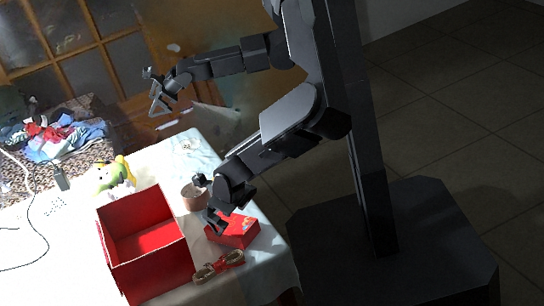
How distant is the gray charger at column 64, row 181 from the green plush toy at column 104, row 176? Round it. Between the green plush toy at column 104, row 176 and the gray charger at column 64, row 181, the distance is 0.2 metres.
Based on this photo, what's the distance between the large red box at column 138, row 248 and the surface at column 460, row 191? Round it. As the crow flies, the large red box at column 138, row 248 to the surface at column 460, row 191 is 1.5 metres.
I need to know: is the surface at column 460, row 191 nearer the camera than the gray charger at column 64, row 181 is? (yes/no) No.
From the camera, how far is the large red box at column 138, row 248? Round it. From the viewpoint of this photo, the large red box at column 138, row 248 is 1.7 metres away.
